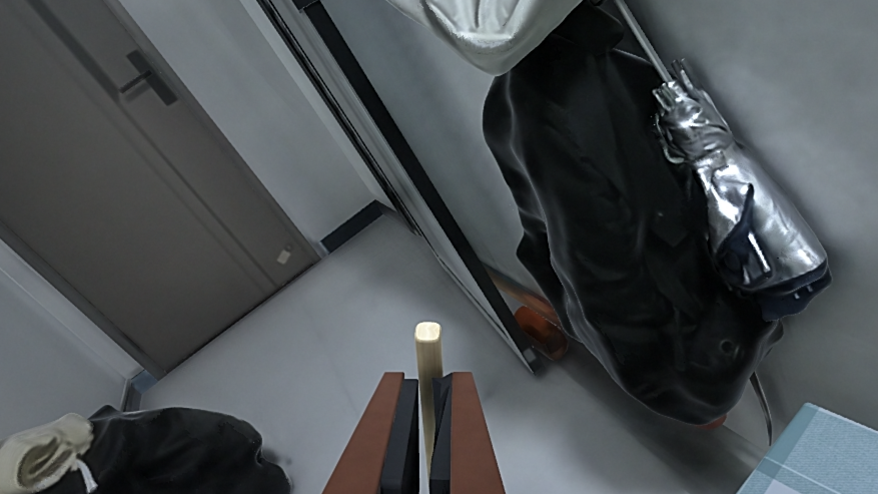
> Tell me whether the black bag at (632,247) sits left of the fingers. Reply YES or NO.
NO
> The gripper must shift which way to line up with the silver umbrella at (778,256), left or right?
right
> Along the approach axis only, how far from the fingertips to the black bag at (632,247) (m)?
0.365
